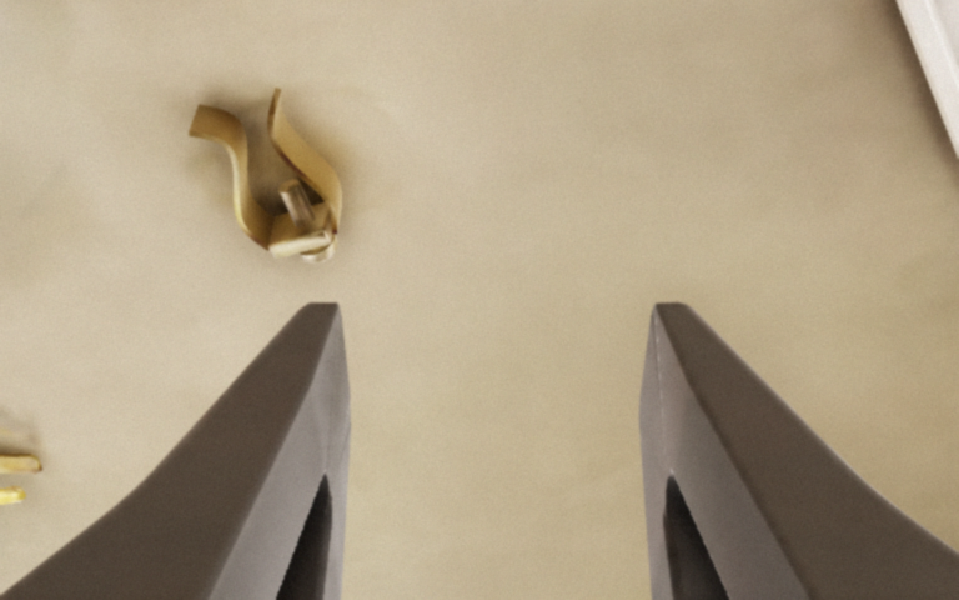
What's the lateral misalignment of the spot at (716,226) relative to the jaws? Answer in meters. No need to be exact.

Right 0.03 meters

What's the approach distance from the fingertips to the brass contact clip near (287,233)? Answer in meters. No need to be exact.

0.03 meters

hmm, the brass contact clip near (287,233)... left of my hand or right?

Left

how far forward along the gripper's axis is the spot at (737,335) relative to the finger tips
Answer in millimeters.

38 millimeters

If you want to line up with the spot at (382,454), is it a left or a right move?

Left

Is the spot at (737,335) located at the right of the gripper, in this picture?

Yes

